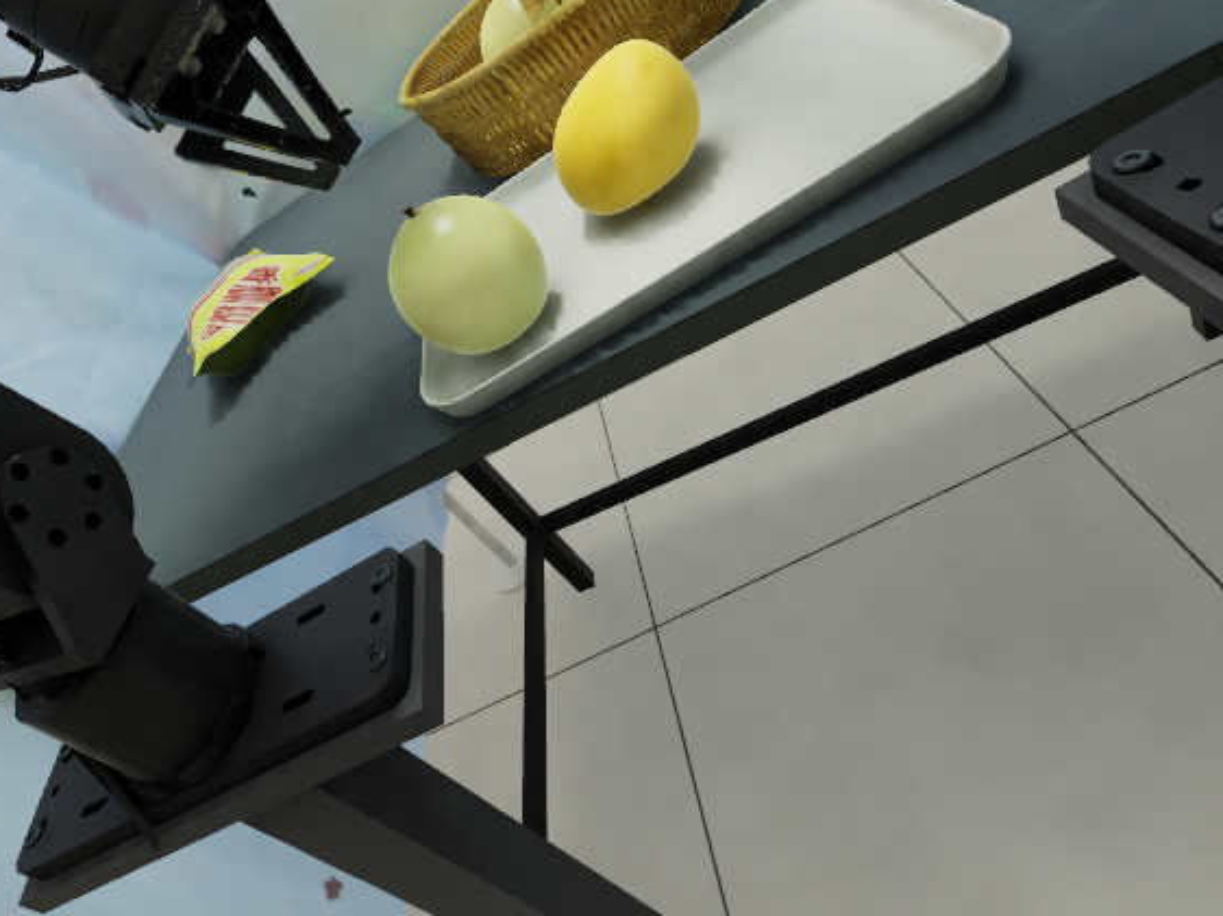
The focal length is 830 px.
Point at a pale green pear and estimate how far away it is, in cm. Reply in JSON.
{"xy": [475, 253], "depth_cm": 38.7}
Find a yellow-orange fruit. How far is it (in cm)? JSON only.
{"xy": [623, 105], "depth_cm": 39.6}
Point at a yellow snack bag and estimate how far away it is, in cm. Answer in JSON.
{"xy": [251, 296], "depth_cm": 65.2}
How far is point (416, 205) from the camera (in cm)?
68.8
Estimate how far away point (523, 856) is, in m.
0.44
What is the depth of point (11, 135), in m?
0.78
